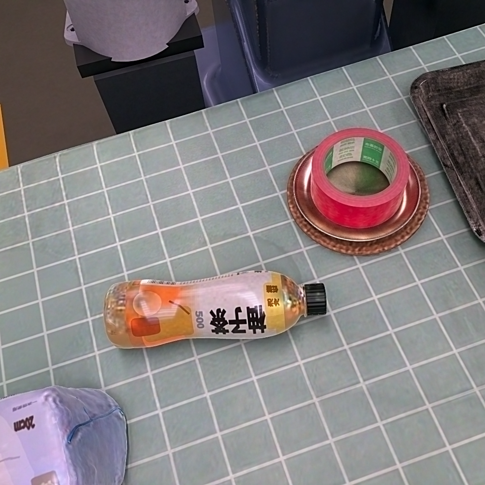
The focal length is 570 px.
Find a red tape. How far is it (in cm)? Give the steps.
Location: (353, 142)
Endpoints: (345, 226), (370, 129)
Size in pixels = √((370 - 345)² + (226 - 129)²) = 100 px
Actual size ≈ 11.0 cm
Depth = focal length · actual size / size in pixels = 570 · 11.0 / 100 = 62.7 cm
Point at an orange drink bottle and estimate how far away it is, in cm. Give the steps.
Location: (209, 314)
Endpoints: (202, 279), (207, 338)
Size in pixels = √((207 - 202)² + (338 - 279)²) = 59 px
Actual size ≈ 5.6 cm
Depth = focal length · actual size / size in pixels = 570 · 5.6 / 59 = 54.1 cm
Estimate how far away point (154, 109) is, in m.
0.833
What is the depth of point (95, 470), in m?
0.455
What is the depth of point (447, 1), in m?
0.806
